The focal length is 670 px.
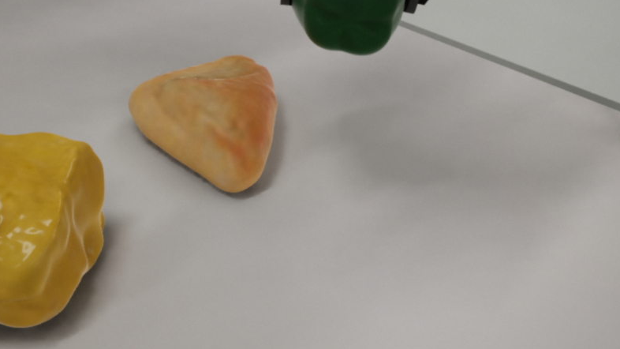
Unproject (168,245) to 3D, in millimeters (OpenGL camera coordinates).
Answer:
(-74, -37, -352)

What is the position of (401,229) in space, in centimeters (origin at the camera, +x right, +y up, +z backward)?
(5.3, -3.2, -38.6)

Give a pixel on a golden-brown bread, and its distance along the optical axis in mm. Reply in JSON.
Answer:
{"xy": [226, 93], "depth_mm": 418}

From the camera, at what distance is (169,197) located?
1.268ft

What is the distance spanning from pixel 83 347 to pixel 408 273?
16.5 cm

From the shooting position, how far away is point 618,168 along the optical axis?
0.475 m

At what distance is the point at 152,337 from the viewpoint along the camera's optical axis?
0.301 m

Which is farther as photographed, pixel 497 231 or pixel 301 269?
pixel 497 231

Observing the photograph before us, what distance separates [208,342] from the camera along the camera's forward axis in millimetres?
302

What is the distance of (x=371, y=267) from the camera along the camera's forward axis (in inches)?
14.02

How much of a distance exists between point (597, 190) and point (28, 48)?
432 mm

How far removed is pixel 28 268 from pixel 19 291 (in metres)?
0.011

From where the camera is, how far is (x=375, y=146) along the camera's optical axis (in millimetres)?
460

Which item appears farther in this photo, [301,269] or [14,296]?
[301,269]

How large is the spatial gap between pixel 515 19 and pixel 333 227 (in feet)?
1.992

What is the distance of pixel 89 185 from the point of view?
325mm

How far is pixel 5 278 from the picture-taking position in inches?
10.68

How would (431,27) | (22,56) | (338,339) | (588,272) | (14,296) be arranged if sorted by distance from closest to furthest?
(14,296), (338,339), (588,272), (22,56), (431,27)

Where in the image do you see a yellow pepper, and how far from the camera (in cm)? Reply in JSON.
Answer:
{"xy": [24, 197], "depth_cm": 29.0}
